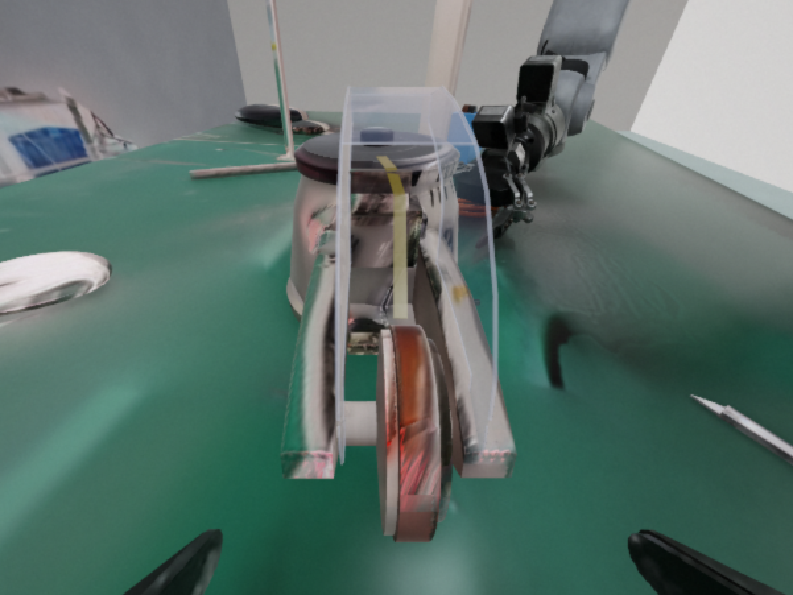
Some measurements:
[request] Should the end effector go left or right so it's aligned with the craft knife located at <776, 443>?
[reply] right
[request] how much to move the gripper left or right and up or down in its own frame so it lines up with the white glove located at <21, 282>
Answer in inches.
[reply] left by 13.4, then up by 2.6
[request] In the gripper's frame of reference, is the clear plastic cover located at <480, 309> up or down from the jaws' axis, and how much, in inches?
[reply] up by 1.9
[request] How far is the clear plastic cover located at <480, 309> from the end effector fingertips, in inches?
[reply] 2.6
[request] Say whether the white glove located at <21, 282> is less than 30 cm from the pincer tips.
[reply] no
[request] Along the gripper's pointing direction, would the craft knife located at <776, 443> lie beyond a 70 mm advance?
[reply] yes
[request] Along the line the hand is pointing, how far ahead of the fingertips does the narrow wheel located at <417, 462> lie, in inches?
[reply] 0.8
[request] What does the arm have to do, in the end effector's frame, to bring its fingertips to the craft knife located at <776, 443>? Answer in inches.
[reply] right by 9.4, then down by 1.5, then forward by 4.8
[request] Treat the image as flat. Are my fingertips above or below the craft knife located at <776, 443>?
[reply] below
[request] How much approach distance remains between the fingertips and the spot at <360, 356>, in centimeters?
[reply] 18.9
